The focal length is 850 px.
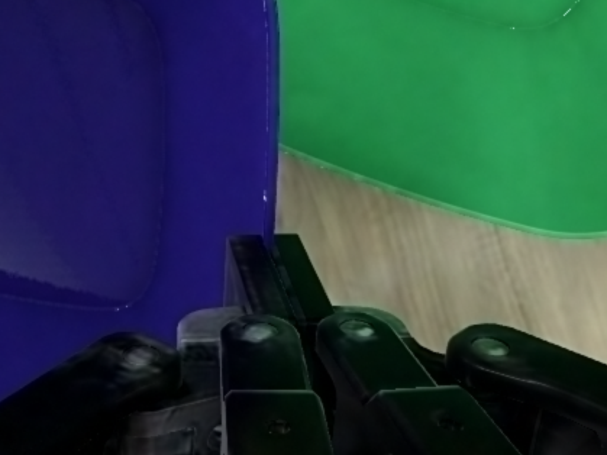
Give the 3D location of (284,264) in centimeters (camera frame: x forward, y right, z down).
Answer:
(15.5, -0.4, 0.7)

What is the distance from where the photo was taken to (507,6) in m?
0.334

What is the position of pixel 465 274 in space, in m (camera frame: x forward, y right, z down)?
(0.381, 0.068, 0.021)

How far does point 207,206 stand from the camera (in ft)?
0.736

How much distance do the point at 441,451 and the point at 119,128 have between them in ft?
0.562

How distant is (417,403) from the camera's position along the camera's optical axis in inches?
4.15

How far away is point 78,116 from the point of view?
0.803ft

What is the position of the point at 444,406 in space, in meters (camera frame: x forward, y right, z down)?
(0.105, 0.017, 0.022)

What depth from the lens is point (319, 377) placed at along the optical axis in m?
0.130

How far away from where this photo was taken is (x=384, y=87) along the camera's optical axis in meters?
0.318

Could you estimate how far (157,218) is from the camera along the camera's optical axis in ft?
0.828

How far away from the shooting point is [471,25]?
336mm

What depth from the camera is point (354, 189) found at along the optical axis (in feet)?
1.223

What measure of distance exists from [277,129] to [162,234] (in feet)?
0.349
